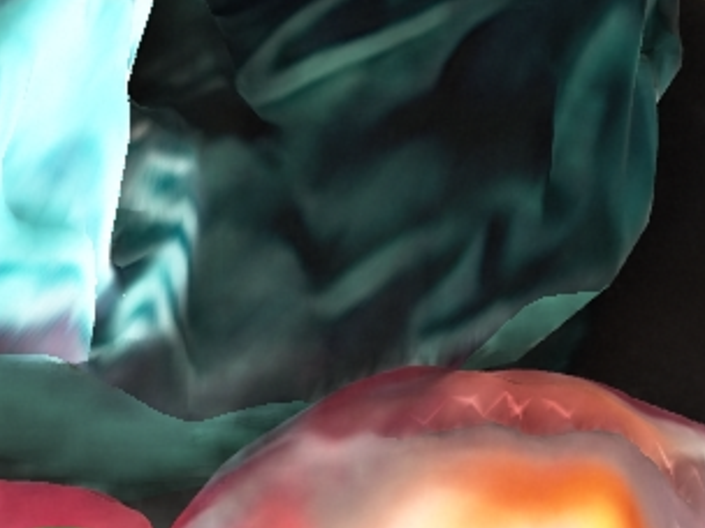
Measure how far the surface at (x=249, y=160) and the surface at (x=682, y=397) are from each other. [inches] 4.0in
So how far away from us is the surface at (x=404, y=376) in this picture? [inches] 44.7in
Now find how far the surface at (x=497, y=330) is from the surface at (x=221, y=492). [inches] 2.9in
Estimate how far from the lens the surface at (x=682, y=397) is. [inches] 46.6in
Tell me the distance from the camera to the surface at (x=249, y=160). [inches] 45.7in
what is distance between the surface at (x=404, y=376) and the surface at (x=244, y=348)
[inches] 1.3in
